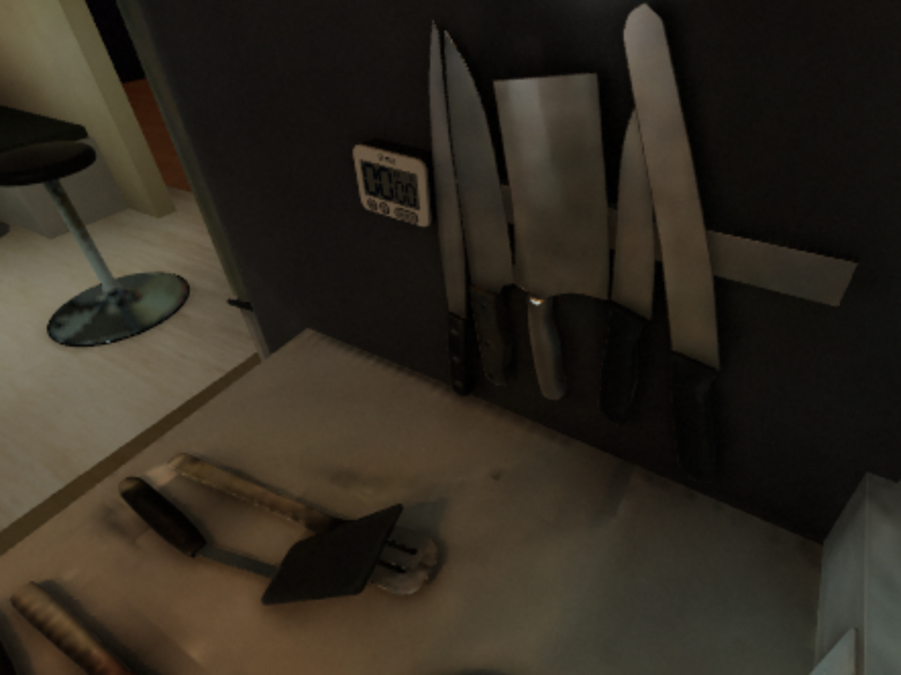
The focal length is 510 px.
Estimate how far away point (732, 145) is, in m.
0.313
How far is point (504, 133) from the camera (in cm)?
37.2
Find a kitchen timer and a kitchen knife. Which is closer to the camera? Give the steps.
Kitchen timer: at (392, 184), depth ≈ 44.4 cm
Kitchen knife: at (639, 209), depth ≈ 35.2 cm
Compare the depths: 35.2 < 44.4
Closer: kitchen knife
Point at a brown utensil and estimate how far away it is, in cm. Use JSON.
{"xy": [190, 463], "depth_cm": 51.5}
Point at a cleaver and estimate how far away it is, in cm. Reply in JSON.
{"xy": [547, 223], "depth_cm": 39.4}
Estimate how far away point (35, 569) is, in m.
0.439
